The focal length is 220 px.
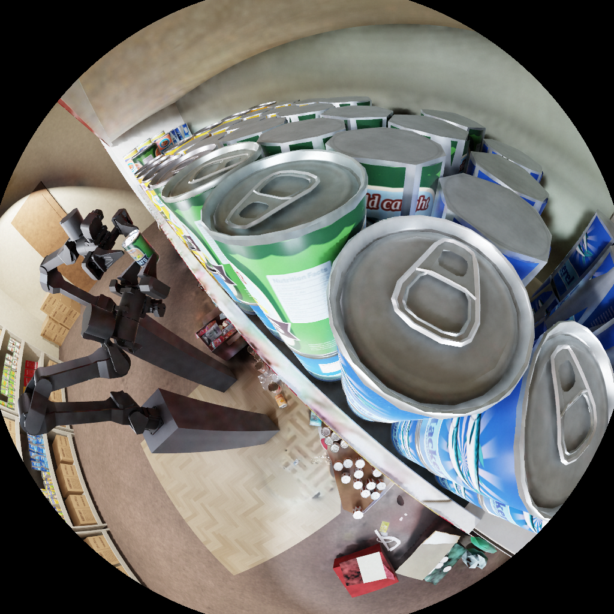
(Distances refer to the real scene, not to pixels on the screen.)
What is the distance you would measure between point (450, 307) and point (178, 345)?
1117mm

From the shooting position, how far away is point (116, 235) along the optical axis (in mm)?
388

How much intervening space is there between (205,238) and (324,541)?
1614mm

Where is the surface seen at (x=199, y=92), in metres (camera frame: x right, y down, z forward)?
(-0.325, -0.649, 0.389)

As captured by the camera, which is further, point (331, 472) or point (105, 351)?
point (331, 472)

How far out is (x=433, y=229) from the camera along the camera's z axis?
0.056 m

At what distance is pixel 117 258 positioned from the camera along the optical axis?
0.353m

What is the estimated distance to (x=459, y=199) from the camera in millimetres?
60

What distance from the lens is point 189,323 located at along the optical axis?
1.772 meters

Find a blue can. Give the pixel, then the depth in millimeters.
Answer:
[403,350], 42 millimeters

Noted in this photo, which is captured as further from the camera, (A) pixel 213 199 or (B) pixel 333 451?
(B) pixel 333 451

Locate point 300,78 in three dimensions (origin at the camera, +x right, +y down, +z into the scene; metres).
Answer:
(-0.011, -0.376, 0.229)

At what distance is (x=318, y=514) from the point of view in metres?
0.914

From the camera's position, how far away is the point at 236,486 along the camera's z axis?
3.483 ft

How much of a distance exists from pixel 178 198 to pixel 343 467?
4.622 feet

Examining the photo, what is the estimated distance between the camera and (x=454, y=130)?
81mm

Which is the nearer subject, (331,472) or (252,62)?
(252,62)

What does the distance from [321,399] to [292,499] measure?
1.374 m
